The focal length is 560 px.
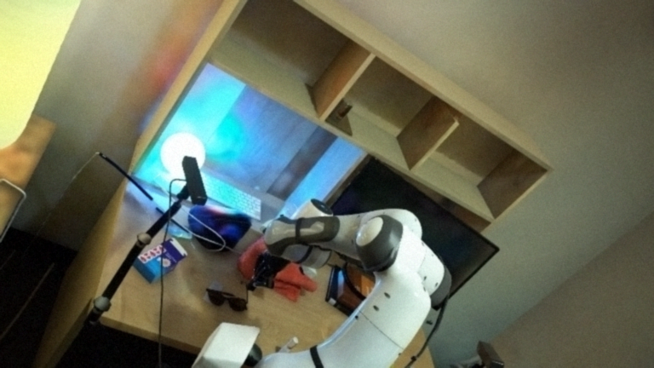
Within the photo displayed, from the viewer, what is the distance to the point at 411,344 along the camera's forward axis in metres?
2.070

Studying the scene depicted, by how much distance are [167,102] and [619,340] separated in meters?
2.173

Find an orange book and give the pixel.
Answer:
[353, 302]

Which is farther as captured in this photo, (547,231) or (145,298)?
(547,231)

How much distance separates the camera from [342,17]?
165.2 centimetres

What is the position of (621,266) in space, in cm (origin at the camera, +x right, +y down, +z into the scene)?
(138.9, 38.8, 265.9)

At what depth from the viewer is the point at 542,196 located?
2.459 metres

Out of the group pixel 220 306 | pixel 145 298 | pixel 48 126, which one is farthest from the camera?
pixel 48 126

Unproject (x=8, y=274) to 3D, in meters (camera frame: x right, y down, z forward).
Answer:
(-1.204, 0.342, 2.128)

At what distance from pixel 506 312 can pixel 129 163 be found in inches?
80.28

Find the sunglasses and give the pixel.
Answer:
(240,307)

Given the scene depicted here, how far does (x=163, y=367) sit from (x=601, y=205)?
208.0cm

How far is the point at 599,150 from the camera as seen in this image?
2342 millimetres

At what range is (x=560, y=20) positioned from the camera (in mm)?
1928

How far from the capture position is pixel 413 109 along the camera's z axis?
2017mm

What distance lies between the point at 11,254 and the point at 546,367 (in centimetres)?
244.9

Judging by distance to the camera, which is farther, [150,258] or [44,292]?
[44,292]

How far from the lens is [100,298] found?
113.7 cm

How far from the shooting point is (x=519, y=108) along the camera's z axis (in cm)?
213.7
